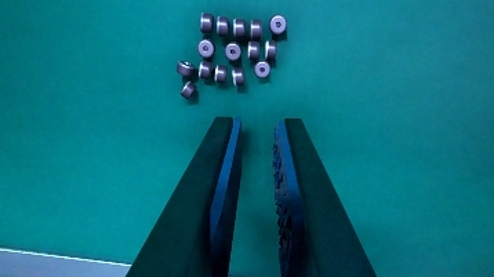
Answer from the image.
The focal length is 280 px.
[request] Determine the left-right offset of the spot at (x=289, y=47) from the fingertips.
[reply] 1.0 cm right.
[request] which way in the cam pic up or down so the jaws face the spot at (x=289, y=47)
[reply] Up.
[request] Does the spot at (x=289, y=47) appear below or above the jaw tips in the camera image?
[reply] Above.
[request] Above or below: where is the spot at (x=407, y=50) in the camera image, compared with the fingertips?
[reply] Above.
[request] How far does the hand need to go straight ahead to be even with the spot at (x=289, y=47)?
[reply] 0.9 cm.
